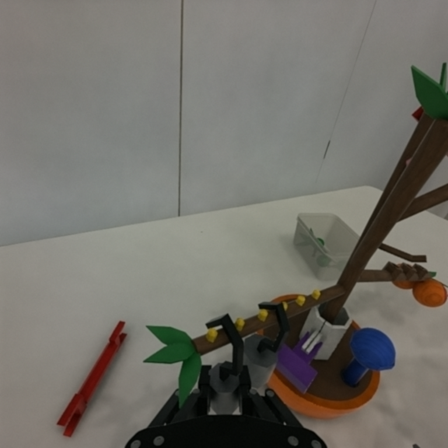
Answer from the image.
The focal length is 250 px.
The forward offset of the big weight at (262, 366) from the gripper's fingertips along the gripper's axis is 0.006 metres.
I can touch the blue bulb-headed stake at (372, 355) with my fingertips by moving 0.121 metres right, 0.001 metres up and 0.028 metres forward.
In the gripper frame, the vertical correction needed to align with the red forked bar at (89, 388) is 0.042 metres down.
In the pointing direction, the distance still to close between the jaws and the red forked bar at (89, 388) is 0.052 metres.
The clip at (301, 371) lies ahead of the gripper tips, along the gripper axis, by 0.032 metres.
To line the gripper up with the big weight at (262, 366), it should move 0.028 metres right and 0.005 metres up.
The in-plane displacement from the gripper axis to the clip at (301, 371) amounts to 0.064 metres right and 0.015 metres down.
